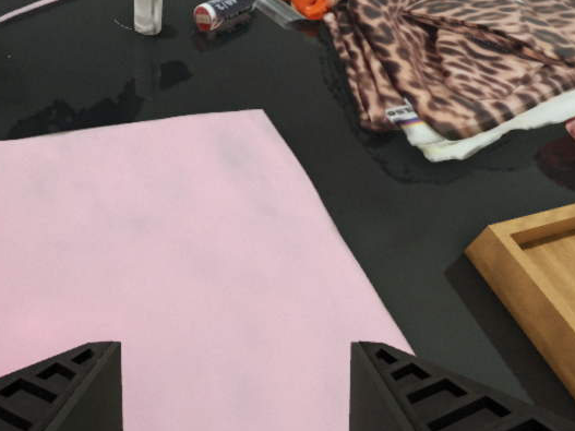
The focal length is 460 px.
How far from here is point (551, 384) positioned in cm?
23.5

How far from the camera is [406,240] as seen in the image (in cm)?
27.2

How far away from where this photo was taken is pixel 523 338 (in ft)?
0.81

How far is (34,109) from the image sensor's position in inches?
10.46

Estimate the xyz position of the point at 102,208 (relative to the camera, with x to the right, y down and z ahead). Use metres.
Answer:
(-0.096, -0.003, 0.230)

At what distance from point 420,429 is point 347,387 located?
17.2 cm

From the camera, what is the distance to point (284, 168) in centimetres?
28.3

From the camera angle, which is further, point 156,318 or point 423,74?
point 423,74

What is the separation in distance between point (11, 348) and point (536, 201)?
0.32 meters

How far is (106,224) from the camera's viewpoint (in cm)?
22.5

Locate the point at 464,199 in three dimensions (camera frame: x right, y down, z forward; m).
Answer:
(0.113, -0.011, 0.306)

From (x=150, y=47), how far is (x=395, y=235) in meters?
0.22

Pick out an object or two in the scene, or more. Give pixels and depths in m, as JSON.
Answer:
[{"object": "leopard print fabric", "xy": [536, 48], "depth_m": 0.354}, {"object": "white thread spool", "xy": [146, 11], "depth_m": 0.326}]

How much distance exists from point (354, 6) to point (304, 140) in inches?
5.46

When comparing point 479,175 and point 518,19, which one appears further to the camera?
point 518,19

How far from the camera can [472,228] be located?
0.29 m

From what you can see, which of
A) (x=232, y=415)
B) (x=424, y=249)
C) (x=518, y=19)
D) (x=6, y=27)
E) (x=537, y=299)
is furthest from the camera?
(x=518, y=19)

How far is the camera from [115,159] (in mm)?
254
